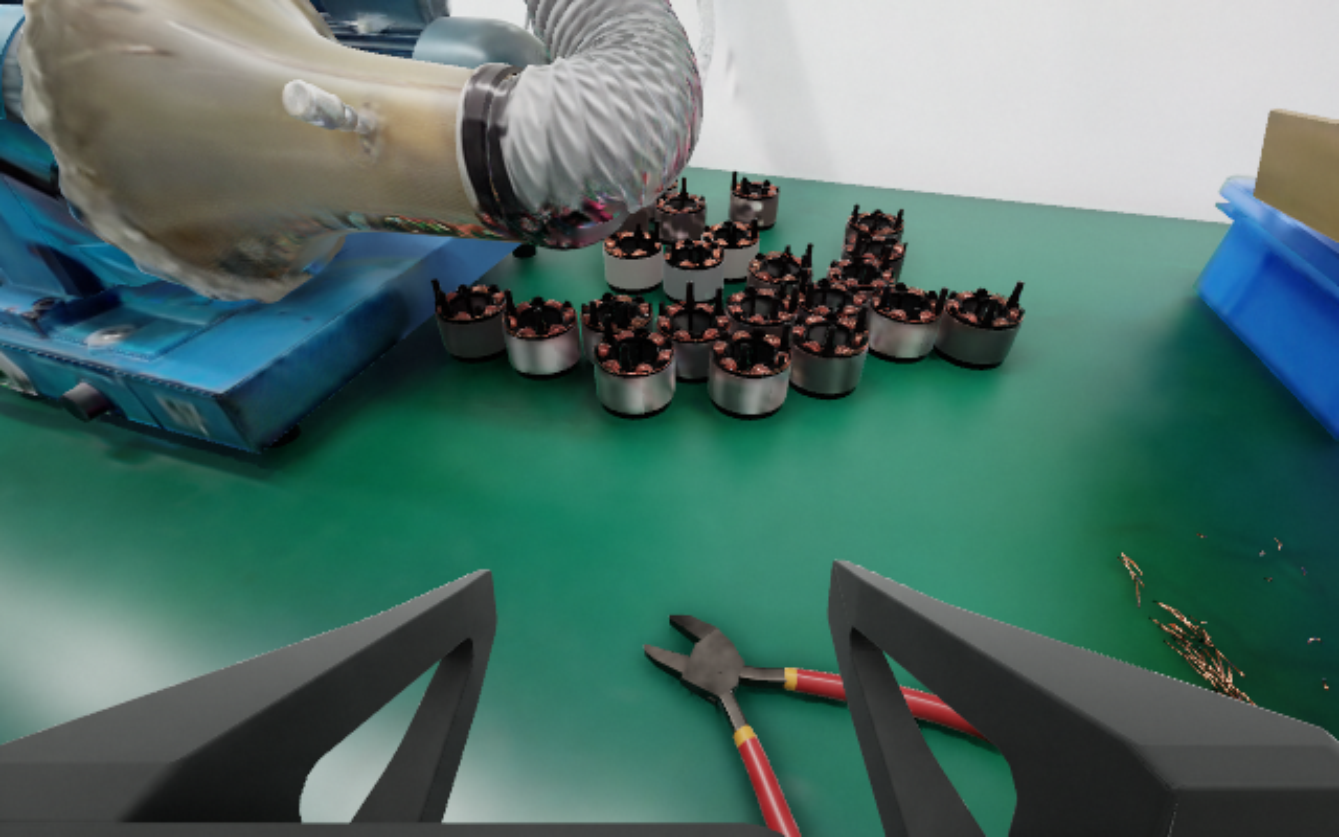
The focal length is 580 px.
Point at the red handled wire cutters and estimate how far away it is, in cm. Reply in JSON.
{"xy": [722, 676], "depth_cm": 21.8}
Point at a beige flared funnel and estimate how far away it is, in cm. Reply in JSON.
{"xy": [220, 141], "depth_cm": 26.7}
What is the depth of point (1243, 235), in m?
0.428
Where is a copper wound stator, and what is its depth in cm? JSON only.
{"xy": [540, 331], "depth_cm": 35.9}
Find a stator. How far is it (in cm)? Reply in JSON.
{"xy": [626, 379], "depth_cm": 33.1}
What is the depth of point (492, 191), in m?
0.261
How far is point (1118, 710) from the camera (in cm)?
5.2
